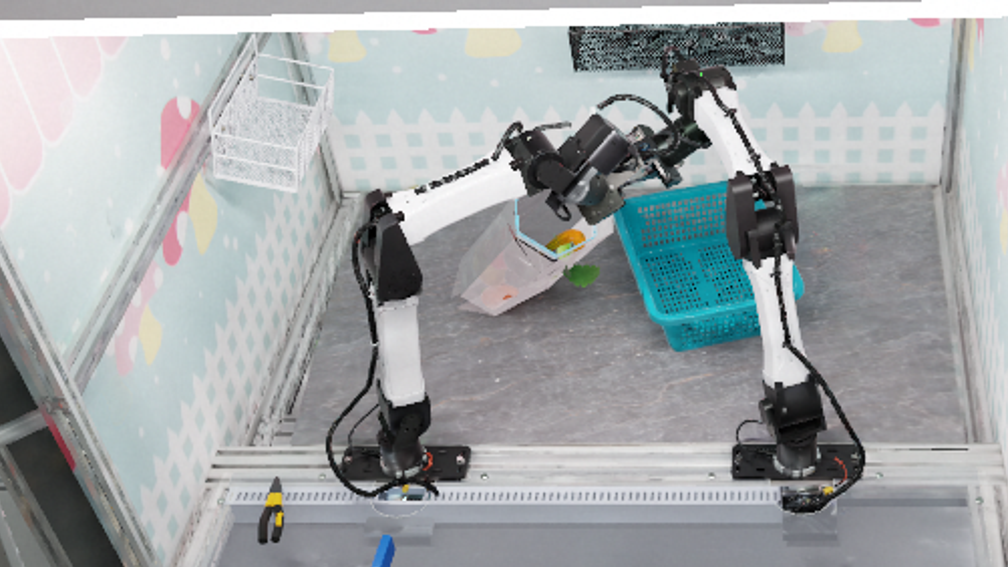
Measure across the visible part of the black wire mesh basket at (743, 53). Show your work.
Actual size ≈ 35.7 cm
Edges: (571, 48), (784, 44)
Size in the image = √((784 - 571)² + (48 - 44)²) = 213 px
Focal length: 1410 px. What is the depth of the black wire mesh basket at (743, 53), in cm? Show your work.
Distance = focal length × actual size / size in the image = 1410 × 35.7 / 213 = 236.3 cm
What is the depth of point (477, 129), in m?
2.699
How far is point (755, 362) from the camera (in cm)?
234.6
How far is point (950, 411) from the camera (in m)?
2.246
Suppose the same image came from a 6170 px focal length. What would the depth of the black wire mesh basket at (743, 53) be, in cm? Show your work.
Distance = focal length × actual size / size in the image = 6170 × 35.7 / 213 = 1034.1 cm
